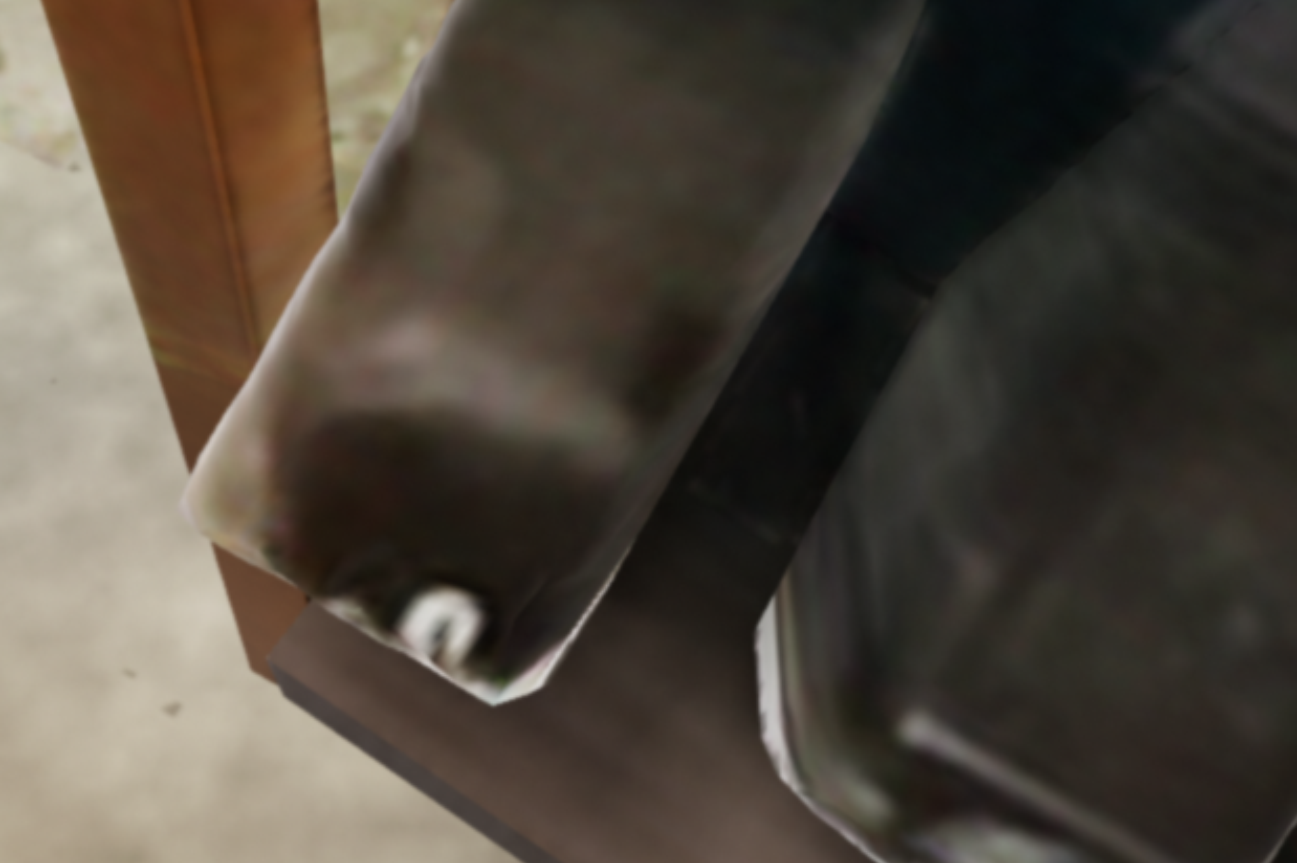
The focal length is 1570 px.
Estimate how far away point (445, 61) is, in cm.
22.9
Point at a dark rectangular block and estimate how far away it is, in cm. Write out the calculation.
Location: (474, 518)
Edge pixels: (408, 82), (781, 287)
Span in the image = √((781 − 408)² + (287 − 82)²) = 426 px
Physical span ≈ 6.9 cm
Distance from the camera = focal length × physical span ÷ span in the image = 1570 × 6.9 ÷ 426 = 25.4 cm
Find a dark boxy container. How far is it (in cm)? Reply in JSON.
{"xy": [1149, 579], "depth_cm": 24.7}
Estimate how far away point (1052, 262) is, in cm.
29.2
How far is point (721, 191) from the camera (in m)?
0.230
